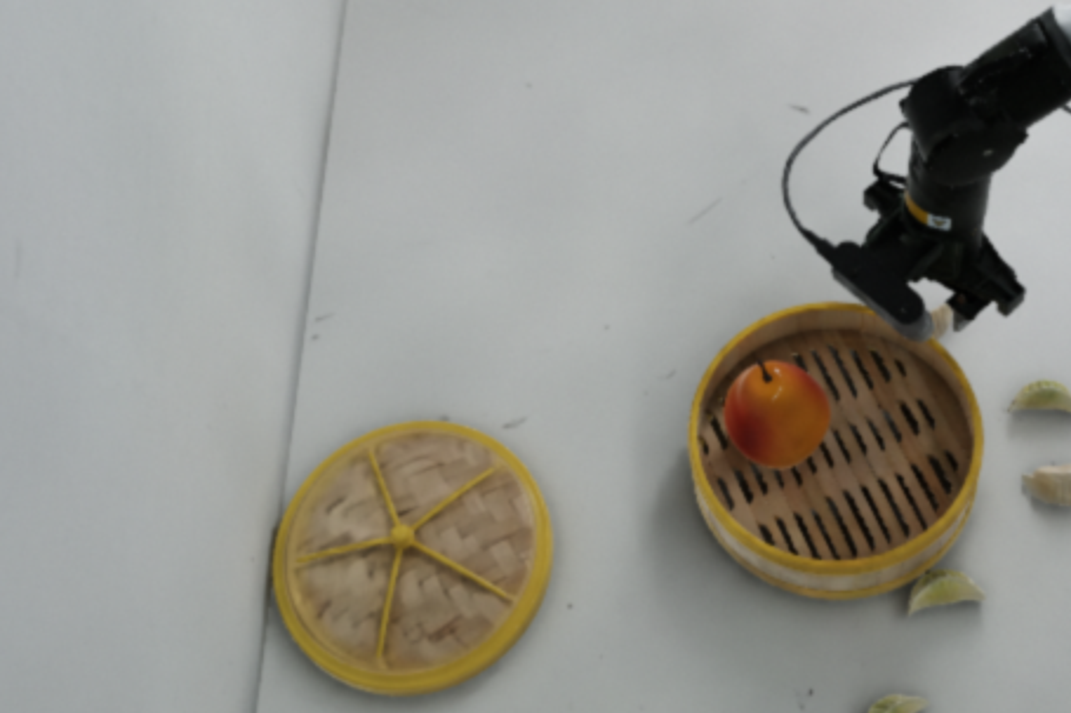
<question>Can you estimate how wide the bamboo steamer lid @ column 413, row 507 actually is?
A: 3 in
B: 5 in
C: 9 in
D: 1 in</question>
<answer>C</answer>
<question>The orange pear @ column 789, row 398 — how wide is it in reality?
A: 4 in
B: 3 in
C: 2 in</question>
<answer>B</answer>
